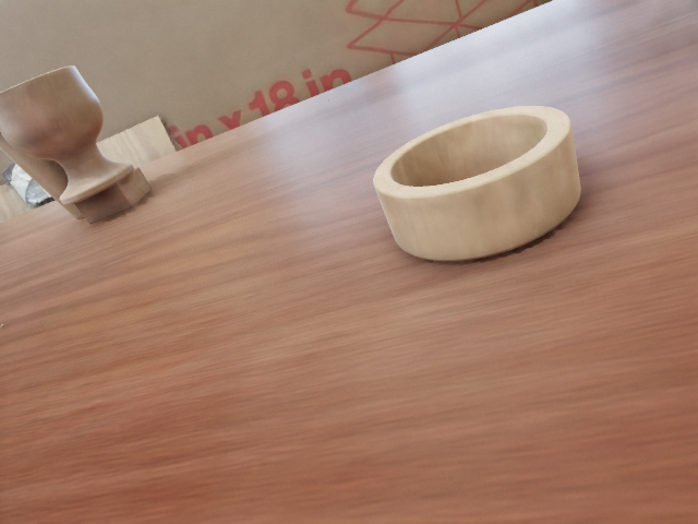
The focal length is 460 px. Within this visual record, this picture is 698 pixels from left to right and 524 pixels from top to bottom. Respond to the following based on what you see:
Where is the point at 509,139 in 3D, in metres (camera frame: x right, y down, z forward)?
(0.037, -0.028, 0.106)

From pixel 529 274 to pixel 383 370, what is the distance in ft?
0.100

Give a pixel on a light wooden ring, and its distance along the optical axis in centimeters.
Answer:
(516,156), 10.8 centimeters

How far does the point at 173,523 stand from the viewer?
0.064 meters

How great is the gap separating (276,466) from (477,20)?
0.334 meters

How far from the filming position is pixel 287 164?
0.670 ft

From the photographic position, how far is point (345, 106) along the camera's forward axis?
26.4cm

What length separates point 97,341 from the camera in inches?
4.89

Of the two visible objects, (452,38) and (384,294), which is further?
(452,38)

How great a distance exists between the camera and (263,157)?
234 millimetres

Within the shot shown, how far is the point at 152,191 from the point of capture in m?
0.272

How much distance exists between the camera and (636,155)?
0.322ft

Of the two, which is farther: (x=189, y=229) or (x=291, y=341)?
(x=189, y=229)

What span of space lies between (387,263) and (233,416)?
0.044 meters

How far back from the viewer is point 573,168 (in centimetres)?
8.6

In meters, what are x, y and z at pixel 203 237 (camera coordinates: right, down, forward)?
(-0.052, -0.009, 0.164)

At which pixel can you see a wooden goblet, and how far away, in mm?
(45,128), 217 mm

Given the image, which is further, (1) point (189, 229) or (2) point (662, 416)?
(1) point (189, 229)

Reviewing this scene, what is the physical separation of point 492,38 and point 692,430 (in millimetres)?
266
